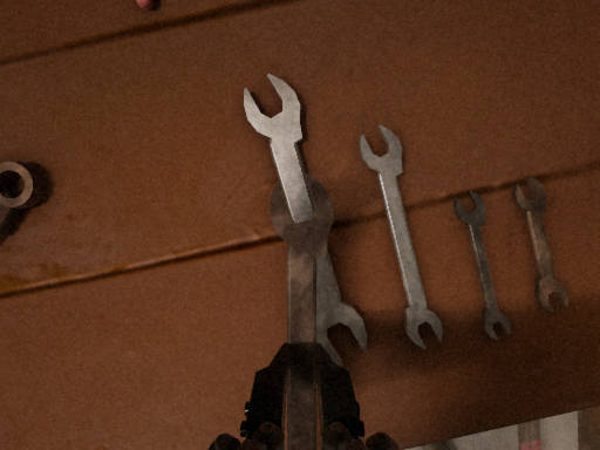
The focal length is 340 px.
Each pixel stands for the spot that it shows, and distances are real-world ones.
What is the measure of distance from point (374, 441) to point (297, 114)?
163mm

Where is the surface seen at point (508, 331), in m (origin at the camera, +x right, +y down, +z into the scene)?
(0.127, 0.065, 0.211)

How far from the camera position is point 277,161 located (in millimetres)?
203

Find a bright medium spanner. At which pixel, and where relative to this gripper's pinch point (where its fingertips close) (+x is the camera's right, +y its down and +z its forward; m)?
(388, 161), offset (0.051, -0.100, 0.025)

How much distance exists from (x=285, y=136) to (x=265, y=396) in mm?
137

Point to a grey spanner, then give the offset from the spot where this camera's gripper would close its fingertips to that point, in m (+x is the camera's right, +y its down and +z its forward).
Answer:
(295, 179), offset (-0.003, -0.089, 0.024)

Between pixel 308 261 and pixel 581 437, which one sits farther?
pixel 581 437

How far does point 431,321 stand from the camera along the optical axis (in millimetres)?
210

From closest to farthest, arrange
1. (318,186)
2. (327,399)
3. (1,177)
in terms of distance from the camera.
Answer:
(327,399), (318,186), (1,177)

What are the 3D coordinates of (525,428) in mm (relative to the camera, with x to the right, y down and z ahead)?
(231, 208, 353)

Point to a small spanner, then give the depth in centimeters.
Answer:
(472,222), 20.7 centimeters

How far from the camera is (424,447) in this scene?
1.091 ft

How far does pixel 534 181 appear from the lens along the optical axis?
0.205 m

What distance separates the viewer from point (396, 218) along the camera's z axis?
20.7cm

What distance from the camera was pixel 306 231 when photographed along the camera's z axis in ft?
0.558

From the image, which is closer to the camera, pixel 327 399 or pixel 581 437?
pixel 327 399

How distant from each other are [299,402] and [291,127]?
14.9cm

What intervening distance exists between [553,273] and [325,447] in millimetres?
183

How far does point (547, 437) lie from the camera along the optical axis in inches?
13.78

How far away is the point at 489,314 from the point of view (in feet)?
0.691

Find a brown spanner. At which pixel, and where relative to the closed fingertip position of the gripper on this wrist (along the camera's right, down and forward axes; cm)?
(541, 259), offset (14.5, -4.2, 2.9)
